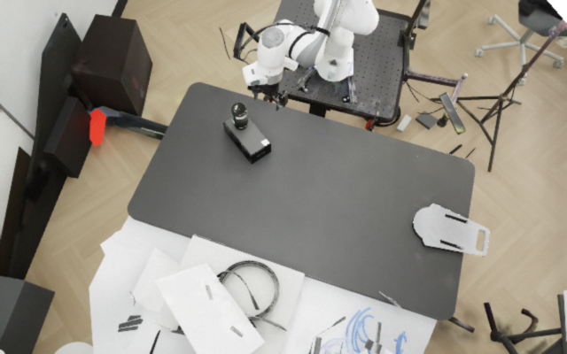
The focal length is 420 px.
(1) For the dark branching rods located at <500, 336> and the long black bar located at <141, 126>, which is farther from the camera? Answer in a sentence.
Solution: Between the long black bar located at <141, 126> and the dark branching rods located at <500, 336>, the one that lies farther from the camera is the long black bar.
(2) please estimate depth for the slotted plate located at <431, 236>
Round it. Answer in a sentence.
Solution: From the lens, the slotted plate located at <431, 236> is about 1.6 m away.
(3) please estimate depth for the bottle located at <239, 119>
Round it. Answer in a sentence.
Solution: The z-distance from the camera to the bottle located at <239, 119> is 1.7 m.
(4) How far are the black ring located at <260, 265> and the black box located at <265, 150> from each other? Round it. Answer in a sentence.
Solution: Between the black ring located at <260, 265> and the black box located at <265, 150>, the distance is 0.5 m.
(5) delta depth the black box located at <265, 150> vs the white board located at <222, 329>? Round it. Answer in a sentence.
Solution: The extra depth of the black box located at <265, 150> over the white board located at <222, 329> is 0.5 m.
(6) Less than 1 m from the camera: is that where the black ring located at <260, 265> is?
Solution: No.
